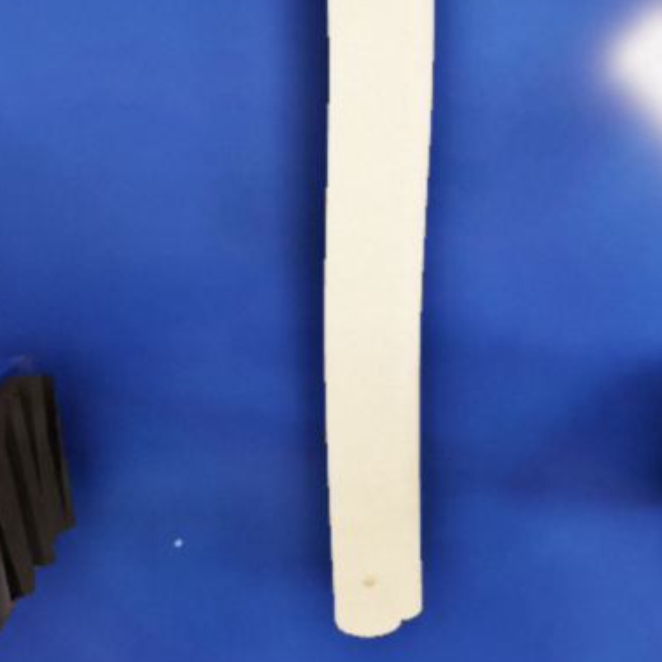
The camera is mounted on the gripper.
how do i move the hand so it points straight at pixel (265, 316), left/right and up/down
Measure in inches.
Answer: 0.5 in left; 0.5 in up
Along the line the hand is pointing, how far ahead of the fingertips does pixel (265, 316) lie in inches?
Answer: approximately 0.3 in
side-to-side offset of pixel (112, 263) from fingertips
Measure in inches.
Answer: 1.2 in left
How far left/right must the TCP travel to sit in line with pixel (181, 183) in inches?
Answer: 0.9 in left
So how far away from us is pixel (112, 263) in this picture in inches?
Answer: approximately 3.4 in
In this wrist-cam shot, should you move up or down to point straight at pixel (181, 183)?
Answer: up
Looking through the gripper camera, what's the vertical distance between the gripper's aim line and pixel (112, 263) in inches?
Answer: 0.7 in up
